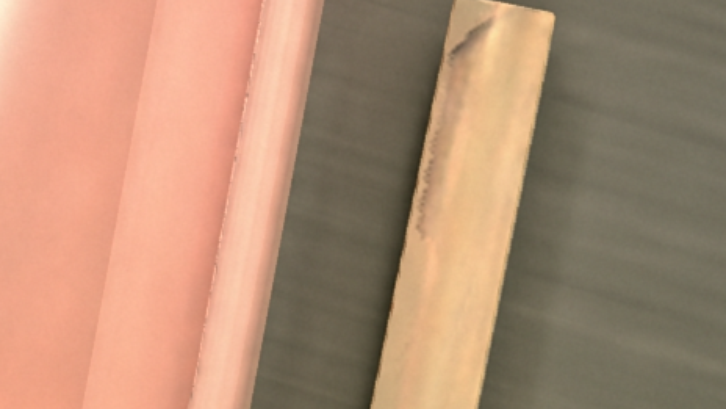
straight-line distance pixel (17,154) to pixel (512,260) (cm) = 6.3
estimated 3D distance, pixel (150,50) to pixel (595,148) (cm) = 5.7
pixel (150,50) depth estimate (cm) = 55.4
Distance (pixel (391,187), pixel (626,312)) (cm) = 3.3
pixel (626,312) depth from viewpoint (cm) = 55.1
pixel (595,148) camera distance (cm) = 55.4
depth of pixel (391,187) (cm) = 55.3
